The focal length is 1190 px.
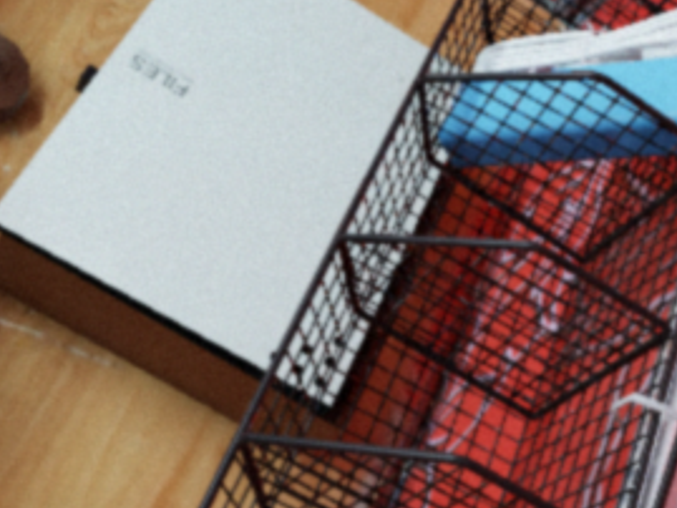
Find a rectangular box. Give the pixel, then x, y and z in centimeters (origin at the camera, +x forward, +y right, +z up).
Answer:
(61, 303), at (79.1, -17.5, -3.1)

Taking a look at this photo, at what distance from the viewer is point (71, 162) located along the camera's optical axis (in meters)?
0.773

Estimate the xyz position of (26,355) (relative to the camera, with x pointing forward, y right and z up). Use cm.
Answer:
(80.0, -19.8, -6.6)

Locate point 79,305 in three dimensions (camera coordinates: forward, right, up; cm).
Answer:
(78.4, -16.2, -3.3)

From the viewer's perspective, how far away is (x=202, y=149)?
31.94 inches

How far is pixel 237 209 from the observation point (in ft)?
2.626

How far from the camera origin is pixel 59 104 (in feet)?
2.900

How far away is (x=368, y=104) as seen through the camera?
34.59 inches

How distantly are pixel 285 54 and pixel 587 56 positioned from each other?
291mm

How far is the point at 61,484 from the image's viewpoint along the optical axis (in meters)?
0.775

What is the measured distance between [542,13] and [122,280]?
0.560m

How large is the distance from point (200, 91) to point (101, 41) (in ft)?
0.426

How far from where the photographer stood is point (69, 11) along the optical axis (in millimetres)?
919

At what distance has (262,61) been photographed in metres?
0.861
